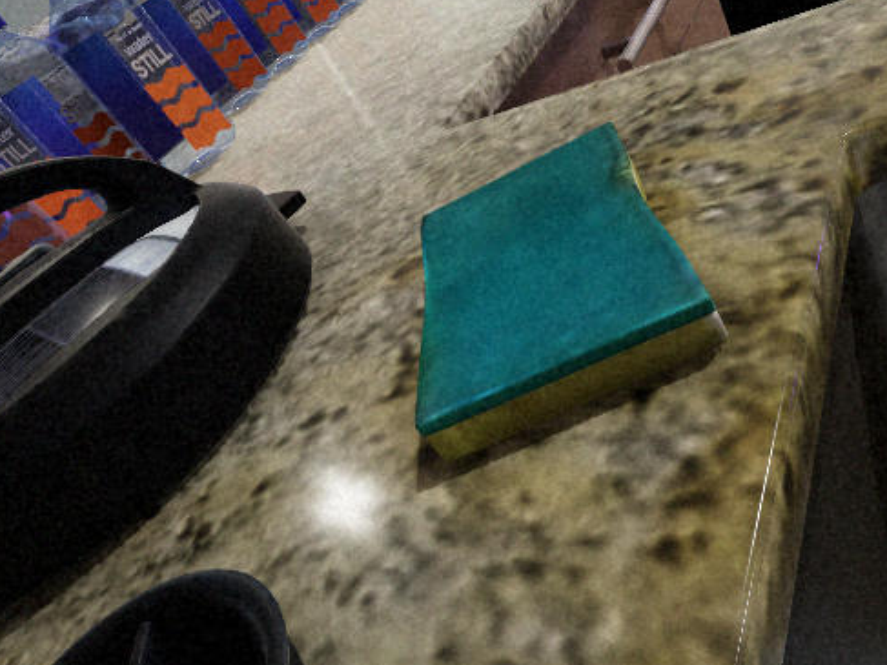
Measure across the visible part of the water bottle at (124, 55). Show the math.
Real span ≈ 7.5 cm
Edges: (85, 90), (156, 27)
Span in pixels = √((156 − 85)² + (90 − 27)²) = 95 px
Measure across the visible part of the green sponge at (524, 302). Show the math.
Real span ≈ 7.2 cm
Edges: (420, 355), (668, 231)
Span in pixels = √((668 − 420)² + (355 − 231)²) = 277 px
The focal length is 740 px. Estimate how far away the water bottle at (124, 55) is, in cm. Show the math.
Depth = focal length × real span / span in pixels = 740 × 7.5 / 95 = 58.4 cm
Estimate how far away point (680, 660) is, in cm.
12.0
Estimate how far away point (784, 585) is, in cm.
13.3
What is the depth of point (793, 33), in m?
0.263
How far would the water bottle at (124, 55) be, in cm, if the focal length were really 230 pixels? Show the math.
Depth = focal length × real span / span in pixels = 230 × 7.5 / 95 = 18.2 cm
